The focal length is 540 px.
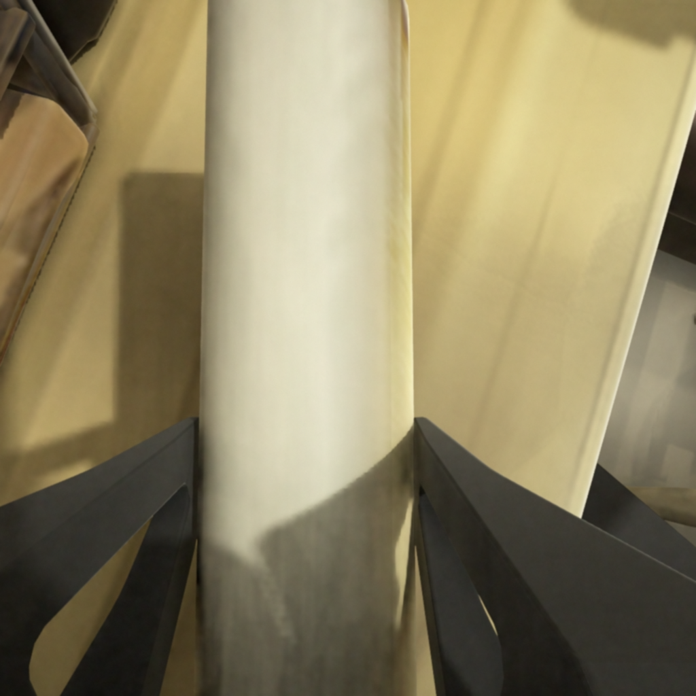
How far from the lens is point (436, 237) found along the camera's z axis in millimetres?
222

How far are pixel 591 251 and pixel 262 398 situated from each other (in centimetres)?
18.9

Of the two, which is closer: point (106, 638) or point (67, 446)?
point (106, 638)

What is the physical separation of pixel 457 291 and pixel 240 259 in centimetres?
14.1

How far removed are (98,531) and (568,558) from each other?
0.06 meters

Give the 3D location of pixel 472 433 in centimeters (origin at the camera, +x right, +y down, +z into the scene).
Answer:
(5.0, 3.4, 21.7)

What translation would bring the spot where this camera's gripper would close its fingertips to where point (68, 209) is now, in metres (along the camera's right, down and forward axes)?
(-0.096, -0.072, 0.087)

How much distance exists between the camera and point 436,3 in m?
0.23

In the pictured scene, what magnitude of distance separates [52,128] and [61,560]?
0.16m

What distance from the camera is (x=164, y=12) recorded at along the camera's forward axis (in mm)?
215

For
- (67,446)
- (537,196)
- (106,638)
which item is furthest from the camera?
(537,196)

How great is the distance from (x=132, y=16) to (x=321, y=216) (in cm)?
17.8

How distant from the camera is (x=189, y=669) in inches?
7.71

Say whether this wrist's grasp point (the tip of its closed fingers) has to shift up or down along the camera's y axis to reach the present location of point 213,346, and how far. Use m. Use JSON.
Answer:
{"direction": "up", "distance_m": 0.020}

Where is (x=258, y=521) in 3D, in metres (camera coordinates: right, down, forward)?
(-0.015, 0.029, 0.091)

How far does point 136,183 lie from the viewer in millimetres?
208

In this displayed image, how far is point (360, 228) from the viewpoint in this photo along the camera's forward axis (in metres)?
0.10

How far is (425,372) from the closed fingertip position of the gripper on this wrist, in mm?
108

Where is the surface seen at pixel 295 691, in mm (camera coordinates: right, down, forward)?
(-9, 56, 88)

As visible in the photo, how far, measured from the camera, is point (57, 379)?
0.649ft

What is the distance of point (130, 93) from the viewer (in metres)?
0.21

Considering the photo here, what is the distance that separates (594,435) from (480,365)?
5.6 cm

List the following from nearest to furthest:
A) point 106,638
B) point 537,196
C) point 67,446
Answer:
1. point 106,638
2. point 67,446
3. point 537,196

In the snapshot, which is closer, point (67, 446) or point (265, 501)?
point (265, 501)

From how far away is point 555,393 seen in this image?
224 mm

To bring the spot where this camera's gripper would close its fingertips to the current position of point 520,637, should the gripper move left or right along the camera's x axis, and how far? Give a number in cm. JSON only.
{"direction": "right", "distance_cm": 2.5}

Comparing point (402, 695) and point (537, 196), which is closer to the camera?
point (402, 695)
